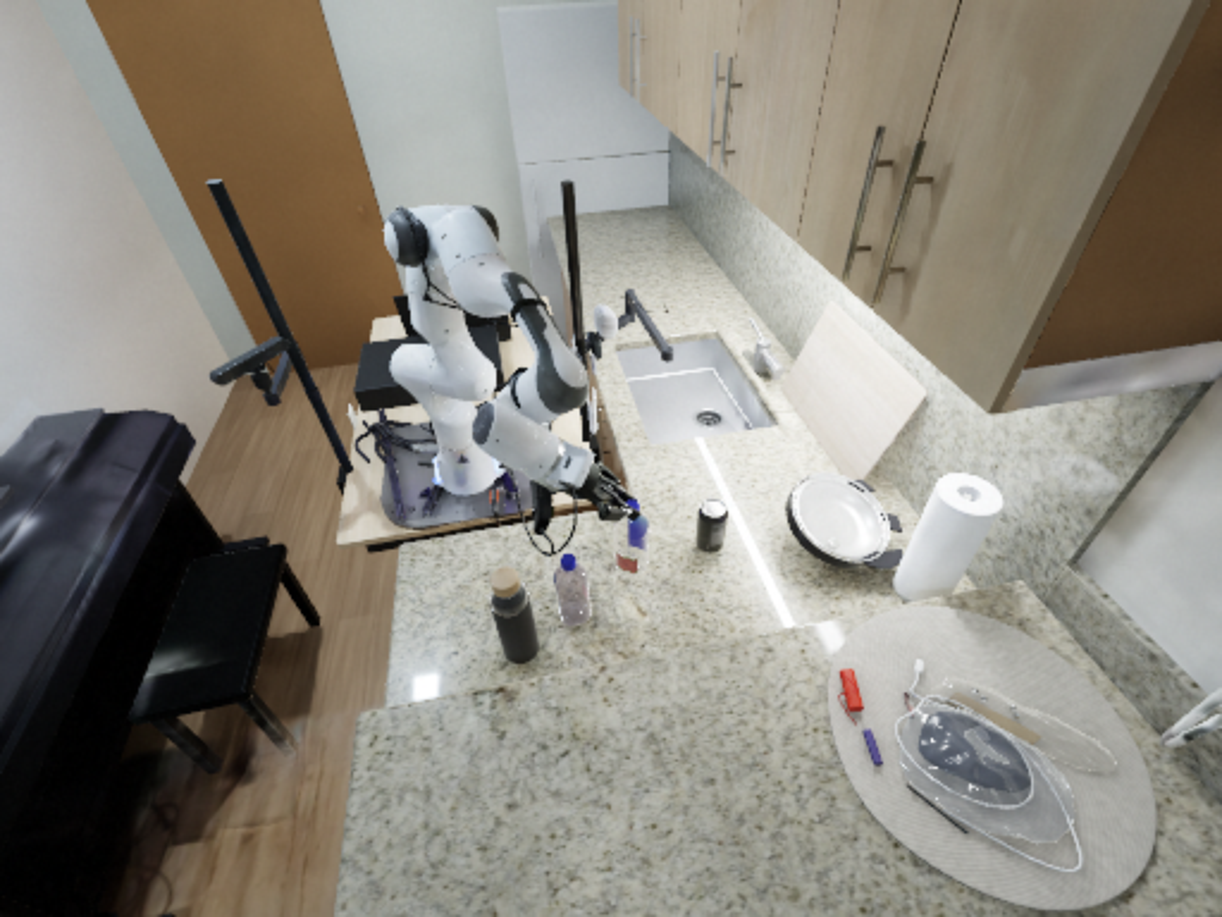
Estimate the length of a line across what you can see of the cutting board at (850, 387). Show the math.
Real span: about 30.2 cm
Edges: (809, 432), (885, 351)
Apparent span = sqrt((885 - 809)^2 + (432 - 351)^2) = 111 px
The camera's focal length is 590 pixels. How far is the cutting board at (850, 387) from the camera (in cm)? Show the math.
Depth = focal length * real span / apparent span = 590 * 30.2 / 111 = 160.5 cm
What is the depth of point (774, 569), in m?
1.290
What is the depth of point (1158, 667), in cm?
87.5
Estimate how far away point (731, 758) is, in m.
0.887
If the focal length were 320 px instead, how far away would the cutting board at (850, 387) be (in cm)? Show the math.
Depth = focal length * real span / apparent span = 320 * 30.2 / 111 = 87.1 cm
